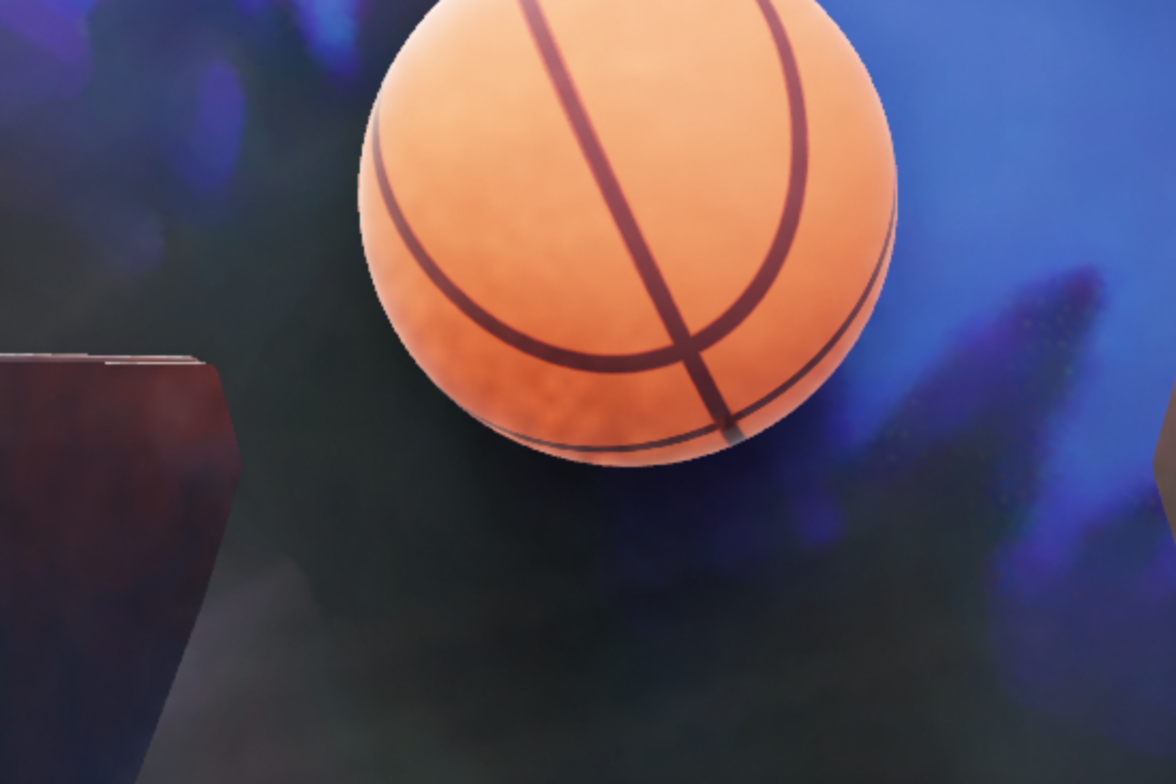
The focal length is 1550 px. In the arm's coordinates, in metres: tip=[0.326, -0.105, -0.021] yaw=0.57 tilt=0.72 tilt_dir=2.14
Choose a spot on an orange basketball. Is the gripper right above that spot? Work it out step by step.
Orange basketball: at (573, 260)
Going straight down, the gripper lands at: (692, 394)
Error right in the picture ≈ -0.012 m
Error up in the picture ≈ 0.013 m
Picture right, in the arm's axes = (cos(yaw), sin(yaw)) = (cos(0.57), sin(0.57)) = (0.842, 0.540)
Picture up, in the arm's axes = (-sin(yaw), cos(yaw)) = (-0.540, 0.842)
Move = error right * picture right + error up * picture up = -0.012 * (0.842, 0.540) + 0.013 * (-0.540, 0.842) = (-0.017, 0.004) m
Goal = tip + move = (0.326, -0.105) + (-0.017, 0.004) = (0.309, -0.101) m
Length of the move = sqrt((-0.017)^2 + 0.004^2) = 0.017 m
Lined up (within 0.02 m)? 0.017 < 0.02, so yes
